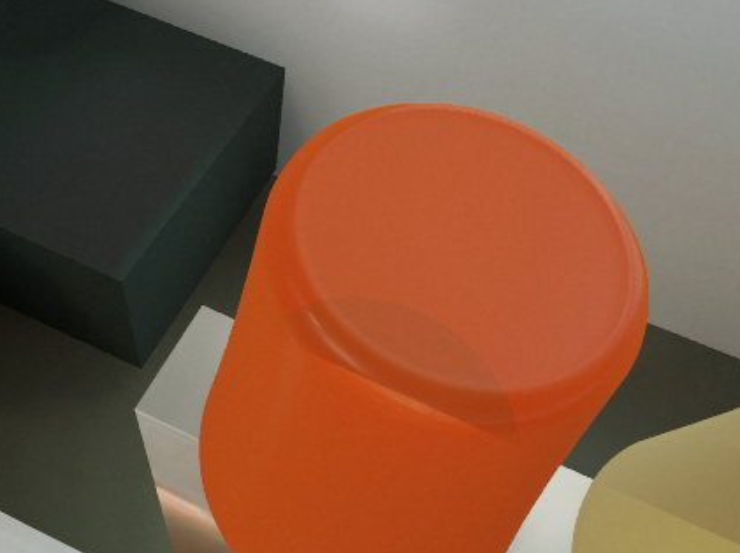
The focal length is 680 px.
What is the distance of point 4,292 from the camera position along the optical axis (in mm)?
966

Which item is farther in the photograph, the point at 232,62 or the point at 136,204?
the point at 232,62

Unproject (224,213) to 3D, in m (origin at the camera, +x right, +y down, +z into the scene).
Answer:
(-0.237, -0.101, 1.057)

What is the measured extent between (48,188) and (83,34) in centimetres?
31.0

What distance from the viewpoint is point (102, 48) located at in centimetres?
99.8

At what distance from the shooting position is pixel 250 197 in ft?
3.805

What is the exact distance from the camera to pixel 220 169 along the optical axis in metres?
0.956

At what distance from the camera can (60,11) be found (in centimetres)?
102.6

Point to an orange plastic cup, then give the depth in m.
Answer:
(355, 346), 0.083 m

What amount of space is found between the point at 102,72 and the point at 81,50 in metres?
0.061

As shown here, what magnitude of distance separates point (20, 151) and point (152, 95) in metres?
0.197

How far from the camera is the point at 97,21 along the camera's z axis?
1027mm

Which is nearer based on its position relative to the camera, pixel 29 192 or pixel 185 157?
pixel 29 192

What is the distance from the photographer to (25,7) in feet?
3.335

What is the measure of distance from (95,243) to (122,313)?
0.334 feet

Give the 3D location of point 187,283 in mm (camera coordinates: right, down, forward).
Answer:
(-285, 9, 1029)

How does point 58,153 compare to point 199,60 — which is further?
point 199,60

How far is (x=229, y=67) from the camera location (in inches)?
40.24
